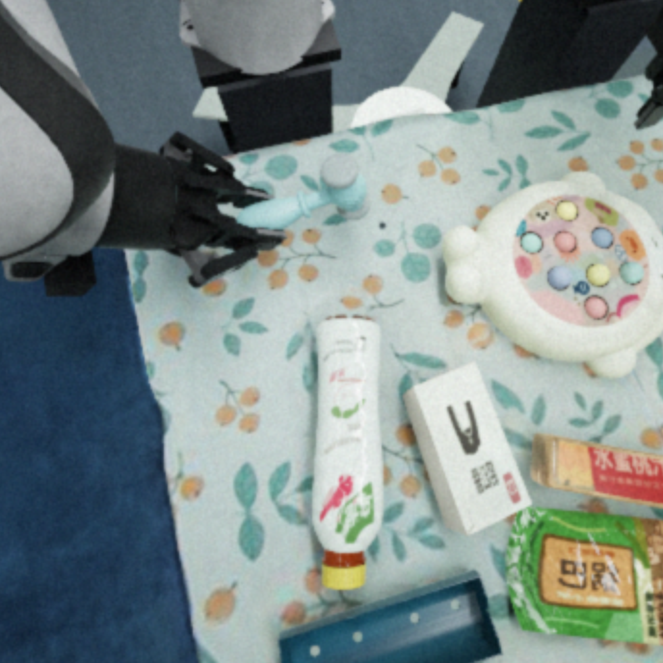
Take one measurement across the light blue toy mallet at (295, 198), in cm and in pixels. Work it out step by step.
Physical size ≈ 12.0 cm
Edges: (239, 213), (365, 181)
Size in the image = √((365 - 239)² + (213 - 181)²) = 130 px
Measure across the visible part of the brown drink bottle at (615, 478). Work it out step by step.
Physical size ≈ 4.5 cm
Edges: (612, 499), (621, 447)
Size in the image = √((621 - 612)² + (499 - 447)²) = 53 px
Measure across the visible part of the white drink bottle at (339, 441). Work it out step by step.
Physical size ≈ 5.6 cm
Edges: (316, 441), (381, 441)
Size in the image = 381 - 316 = 65 px
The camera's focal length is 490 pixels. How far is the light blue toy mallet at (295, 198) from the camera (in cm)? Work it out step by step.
Depth = focal length · physical size / size in the image = 490 · 12.0 / 130 = 45.2 cm
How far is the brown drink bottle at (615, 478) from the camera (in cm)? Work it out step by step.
Depth = focal length · physical size / size in the image = 490 · 4.5 / 53 = 41.6 cm
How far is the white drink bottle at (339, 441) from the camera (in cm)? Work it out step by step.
Depth = focal length · physical size / size in the image = 490 · 5.6 / 65 = 42.2 cm
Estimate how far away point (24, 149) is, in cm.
16.4
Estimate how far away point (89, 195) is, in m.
0.20
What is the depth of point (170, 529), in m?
0.44
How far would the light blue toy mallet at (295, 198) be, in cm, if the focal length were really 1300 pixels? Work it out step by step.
Depth = focal length · physical size / size in the image = 1300 · 12.0 / 130 = 120.0 cm
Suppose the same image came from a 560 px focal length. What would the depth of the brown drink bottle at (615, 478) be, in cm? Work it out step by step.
Depth = focal length · physical size / size in the image = 560 · 4.5 / 53 = 47.5 cm
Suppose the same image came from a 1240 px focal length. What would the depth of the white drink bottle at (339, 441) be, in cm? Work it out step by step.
Depth = focal length · physical size / size in the image = 1240 · 5.6 / 65 = 106.8 cm
